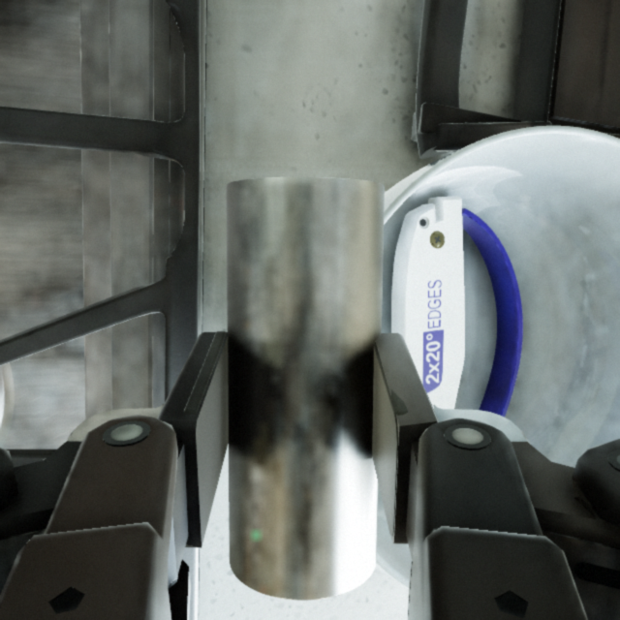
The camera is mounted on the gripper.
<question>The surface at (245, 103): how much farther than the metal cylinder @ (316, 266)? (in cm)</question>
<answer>17.0 centimeters</answer>
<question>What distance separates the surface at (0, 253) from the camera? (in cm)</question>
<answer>27.6 centimeters</answer>
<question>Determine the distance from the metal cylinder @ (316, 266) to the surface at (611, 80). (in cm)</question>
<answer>28.1 centimeters</answer>
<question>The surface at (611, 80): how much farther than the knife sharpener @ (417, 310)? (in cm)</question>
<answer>5.9 centimeters</answer>
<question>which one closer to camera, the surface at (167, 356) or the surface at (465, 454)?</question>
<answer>the surface at (465, 454)</answer>
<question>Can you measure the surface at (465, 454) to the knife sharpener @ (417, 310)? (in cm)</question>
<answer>17.7 centimeters</answer>
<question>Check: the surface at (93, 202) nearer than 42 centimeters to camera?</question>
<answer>yes</answer>
